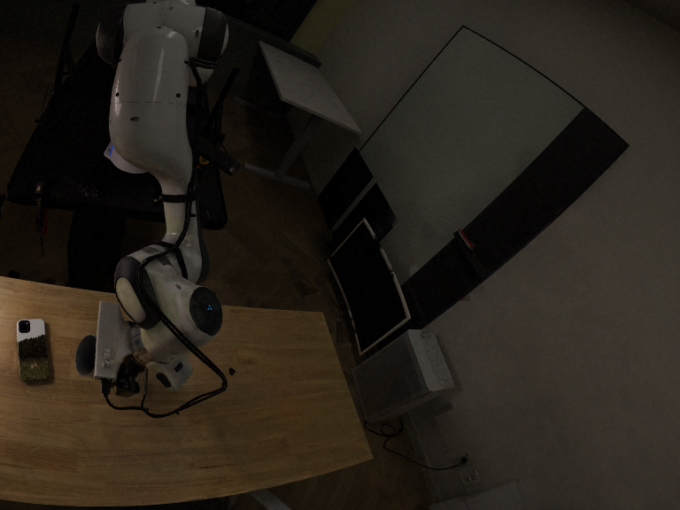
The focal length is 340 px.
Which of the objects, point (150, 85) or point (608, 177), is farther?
point (608, 177)

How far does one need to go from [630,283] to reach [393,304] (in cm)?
121.7

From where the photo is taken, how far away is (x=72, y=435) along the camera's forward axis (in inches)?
18.21

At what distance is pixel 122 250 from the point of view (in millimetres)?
1523

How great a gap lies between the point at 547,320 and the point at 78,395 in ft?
5.716

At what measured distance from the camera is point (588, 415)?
1099 millimetres

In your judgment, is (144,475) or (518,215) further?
(518,215)

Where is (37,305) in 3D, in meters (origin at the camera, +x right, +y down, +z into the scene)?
(-0.711, 0.120, 0.565)

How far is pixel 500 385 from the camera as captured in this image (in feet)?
4.869

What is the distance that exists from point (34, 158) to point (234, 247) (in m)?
1.414

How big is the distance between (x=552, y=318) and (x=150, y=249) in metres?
1.584

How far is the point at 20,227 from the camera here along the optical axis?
45.96 inches

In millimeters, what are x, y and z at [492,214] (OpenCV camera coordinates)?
(812, -214, 1668)

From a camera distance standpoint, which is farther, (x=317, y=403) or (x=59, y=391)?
(x=317, y=403)

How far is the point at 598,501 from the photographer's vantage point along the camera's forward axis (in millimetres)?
917

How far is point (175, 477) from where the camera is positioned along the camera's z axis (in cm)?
54.5

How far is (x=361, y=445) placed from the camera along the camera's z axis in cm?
86.6
